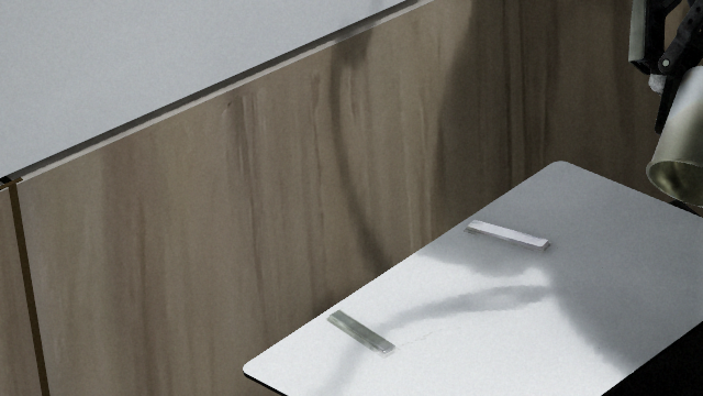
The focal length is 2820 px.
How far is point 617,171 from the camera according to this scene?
91.38 inches

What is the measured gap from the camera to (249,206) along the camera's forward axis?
2.084 metres

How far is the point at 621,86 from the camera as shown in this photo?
227.8 cm

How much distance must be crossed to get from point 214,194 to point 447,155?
0.724 feet

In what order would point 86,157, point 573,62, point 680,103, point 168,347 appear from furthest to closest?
point 573,62 > point 168,347 > point 86,157 > point 680,103

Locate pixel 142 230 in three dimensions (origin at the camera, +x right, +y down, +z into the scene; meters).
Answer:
(-0.150, 0.023, 2.029)

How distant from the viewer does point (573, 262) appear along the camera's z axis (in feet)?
5.964

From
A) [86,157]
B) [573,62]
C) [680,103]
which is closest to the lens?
[680,103]

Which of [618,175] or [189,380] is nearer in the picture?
[189,380]

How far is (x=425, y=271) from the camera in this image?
1828 mm

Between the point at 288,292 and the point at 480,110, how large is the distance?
20.7 cm

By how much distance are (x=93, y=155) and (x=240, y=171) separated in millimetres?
135

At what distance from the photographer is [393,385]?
1727mm

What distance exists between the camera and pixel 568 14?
220.3 centimetres

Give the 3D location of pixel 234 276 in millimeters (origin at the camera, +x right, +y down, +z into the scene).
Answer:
(-87, 59, 2106)

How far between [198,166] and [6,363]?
0.197 metres

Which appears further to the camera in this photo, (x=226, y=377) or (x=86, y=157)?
(x=226, y=377)

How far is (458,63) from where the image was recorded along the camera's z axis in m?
2.152

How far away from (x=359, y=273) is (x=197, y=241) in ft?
0.561

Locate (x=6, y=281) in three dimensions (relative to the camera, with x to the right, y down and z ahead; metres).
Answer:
(-0.241, 0.058, 1.972)

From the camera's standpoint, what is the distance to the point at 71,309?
2.021 metres
